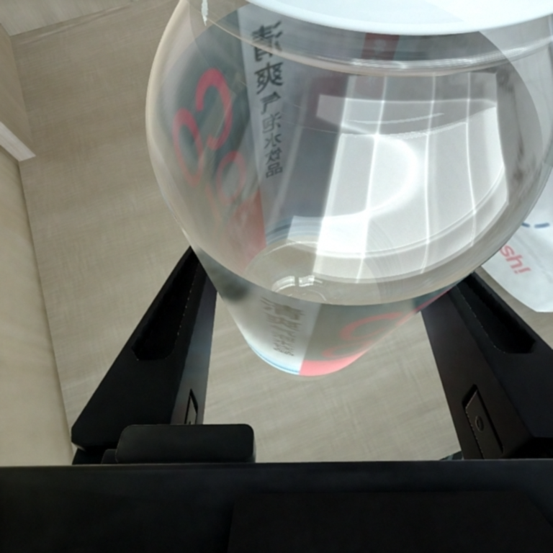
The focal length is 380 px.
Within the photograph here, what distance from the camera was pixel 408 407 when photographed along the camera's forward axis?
0.876 ft

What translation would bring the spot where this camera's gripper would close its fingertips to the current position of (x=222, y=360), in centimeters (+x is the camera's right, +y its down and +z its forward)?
(-5.1, 7.1, 16.0)

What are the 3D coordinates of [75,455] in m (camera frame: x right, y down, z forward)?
(-0.032, 0.029, 0.062)

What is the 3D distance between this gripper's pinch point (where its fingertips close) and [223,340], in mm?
181

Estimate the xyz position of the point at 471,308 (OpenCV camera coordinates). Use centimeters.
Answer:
(4.6, 0.8, 9.1)

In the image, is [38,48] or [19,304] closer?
[19,304]

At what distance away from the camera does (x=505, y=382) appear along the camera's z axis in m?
0.069

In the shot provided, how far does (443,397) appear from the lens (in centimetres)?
26.9

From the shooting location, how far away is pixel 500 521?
37 millimetres

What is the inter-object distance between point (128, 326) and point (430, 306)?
242 mm

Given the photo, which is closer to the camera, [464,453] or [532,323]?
[464,453]

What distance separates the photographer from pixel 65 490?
0.046 meters

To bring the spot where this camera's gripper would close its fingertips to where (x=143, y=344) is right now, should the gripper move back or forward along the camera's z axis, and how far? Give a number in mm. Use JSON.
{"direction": "back", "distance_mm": 36}

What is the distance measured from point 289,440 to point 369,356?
81 millimetres

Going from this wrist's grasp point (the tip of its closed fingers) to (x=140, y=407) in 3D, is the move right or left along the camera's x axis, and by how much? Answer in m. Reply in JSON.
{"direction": "left", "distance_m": 0.035}

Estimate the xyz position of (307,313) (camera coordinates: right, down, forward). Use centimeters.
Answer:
(0.4, 0.5, 5.5)

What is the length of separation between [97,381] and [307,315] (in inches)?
10.47

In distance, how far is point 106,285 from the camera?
0.298 m

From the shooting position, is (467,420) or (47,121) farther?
(47,121)

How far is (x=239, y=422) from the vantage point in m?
0.266

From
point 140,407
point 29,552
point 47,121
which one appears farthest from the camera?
point 47,121

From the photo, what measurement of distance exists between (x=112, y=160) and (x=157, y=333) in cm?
29.4

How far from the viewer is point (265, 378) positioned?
275mm

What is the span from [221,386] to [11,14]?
1.305 feet

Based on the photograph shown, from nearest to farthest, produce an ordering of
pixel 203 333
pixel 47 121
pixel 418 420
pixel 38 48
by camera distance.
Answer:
pixel 203 333 < pixel 418 420 < pixel 47 121 < pixel 38 48

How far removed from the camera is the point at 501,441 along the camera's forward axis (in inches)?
2.70

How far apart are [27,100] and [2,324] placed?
0.758ft
